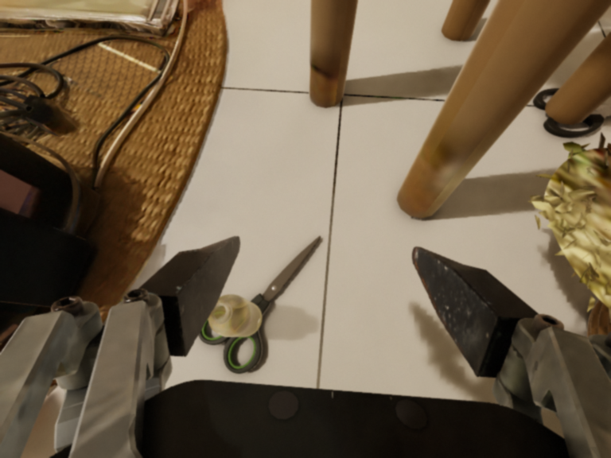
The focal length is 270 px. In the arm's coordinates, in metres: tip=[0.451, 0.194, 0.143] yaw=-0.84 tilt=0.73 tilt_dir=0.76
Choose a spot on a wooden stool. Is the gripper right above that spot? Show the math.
Wooden stool: at (544, 29)
Going straight down, the gripper lands at: (318, 295)
Gap right in the image ≈ 0.113 m
Gap up in the image ≈ 0.117 m
Image right, in the arm's axes = (cos(yaw), sin(yaw)) = (cos(-0.84), sin(-0.84)) = (0.667, -0.745)
Image up, in the arm's axes = (-sin(yaw), cos(yaw)) = (0.745, 0.667)
Move = gap right * image right + gap up * image up = 0.113 * (0.667, -0.745) + 0.117 * (0.745, 0.667) = (0.163, -0.006) m
Goal = tip + move = (0.451, 0.194) + (0.163, -0.006) = (0.614, 0.188) m
Length of the move = sqrt(0.163^2 + (-0.006)^2) = 0.163 m
Lined up (within 0.02 m)? 0.163 >= 0.02, so no
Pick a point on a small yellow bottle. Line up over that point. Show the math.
Small yellow bottle: at (228, 318)
Going straight down, the gripper lands at: (318, 295)
Gap right in the image ≈ -0.070 m
Gap up in the image ≈ -0.035 m
Image right, in the arm's axes = (cos(yaw), sin(yaw)) = (cos(-0.84), sin(-0.84)) = (0.667, -0.745)
Image up, in the arm's axes = (-sin(yaw), cos(yaw)) = (0.745, 0.667)
Move = gap right * image right + gap up * image up = -0.070 * (0.667, -0.745) + (-0.035) * (0.745, 0.667) = (-0.073, 0.029) m
Goal = tip + move = (0.451, 0.194) + (-0.073, 0.029) = (0.378, 0.223) m
Length of the move = sqrt((-0.073)^2 + 0.029^2) = 0.079 m
Lined up already (within 0.02 m)? 0.079 >= 0.02, so no
